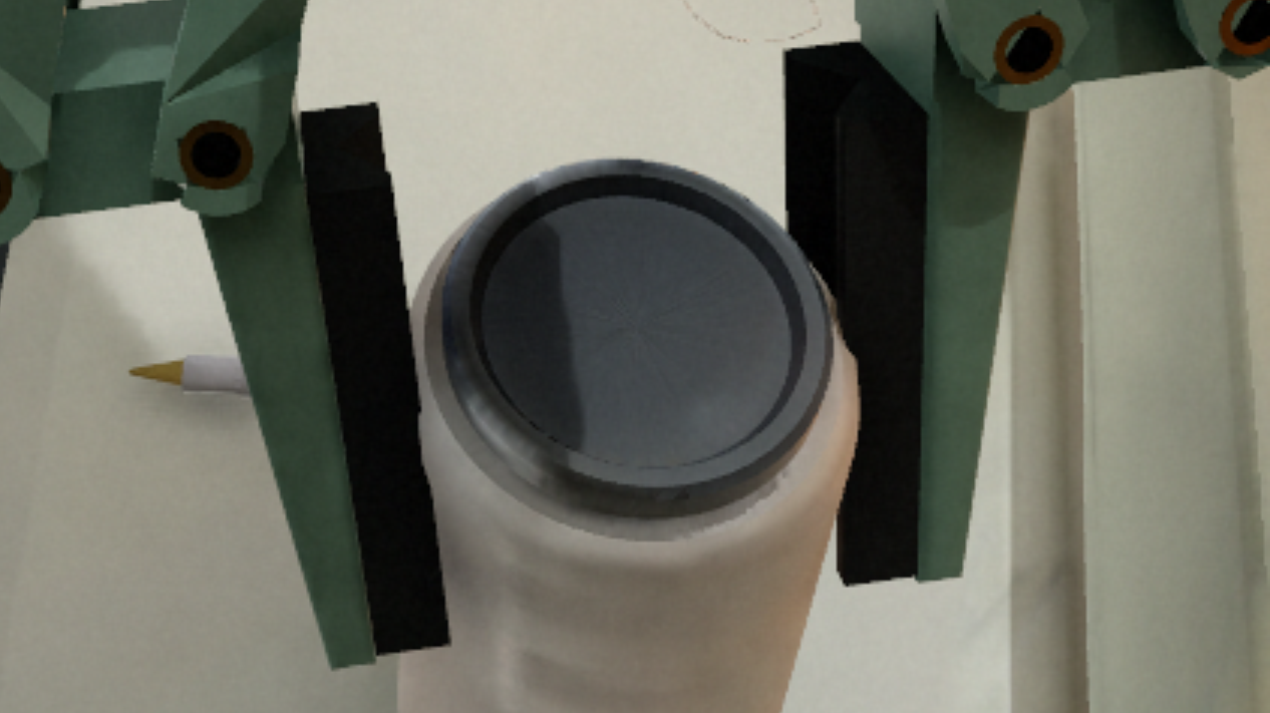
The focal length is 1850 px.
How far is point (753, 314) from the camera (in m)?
0.168
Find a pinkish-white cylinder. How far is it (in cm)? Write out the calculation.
Pixel: (654, 558)
Opposite edges: (433, 513), (833, 526)
Size in pixels = √((833 - 433)² + (526 - 513)²) = 400 px
True size ≈ 3.7 cm
Distance from the camera = focal length · true size / size in pixels = 1850 · 3.7 / 400 = 17.1 cm
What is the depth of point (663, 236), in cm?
17.2
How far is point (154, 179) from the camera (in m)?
0.155
